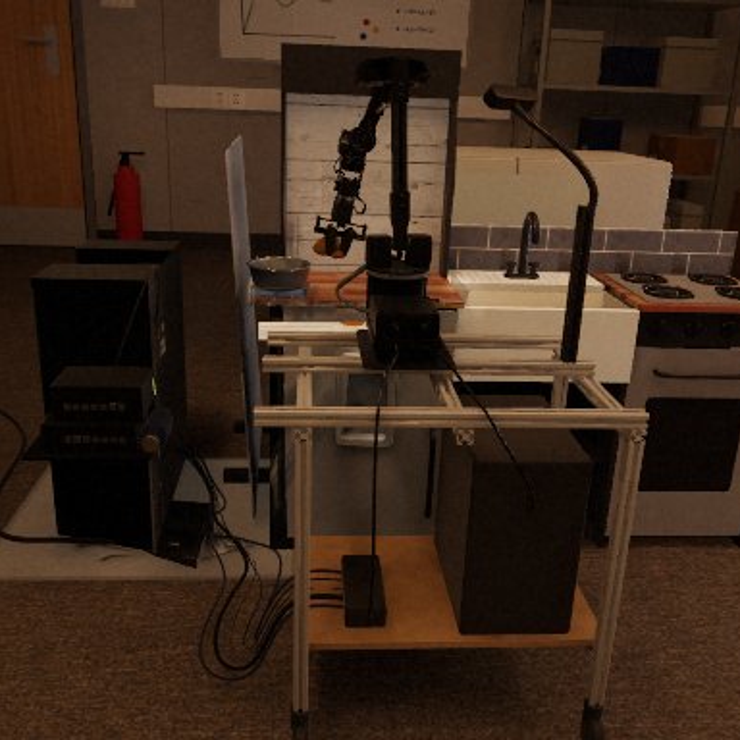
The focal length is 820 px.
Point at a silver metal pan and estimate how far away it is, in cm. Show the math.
Position in the image: (270, 266)
Opposite edges: (251, 271), (309, 271)
Apparent size = 309 - 251 = 58 px
Actual size ~ 10.5 cm
Distance from the camera = focal length * actual size / apparent size = 820 * 10.5 / 58 = 148.4 cm
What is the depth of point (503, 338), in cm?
130.7
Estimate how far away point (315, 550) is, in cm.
133.2
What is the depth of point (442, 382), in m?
1.175
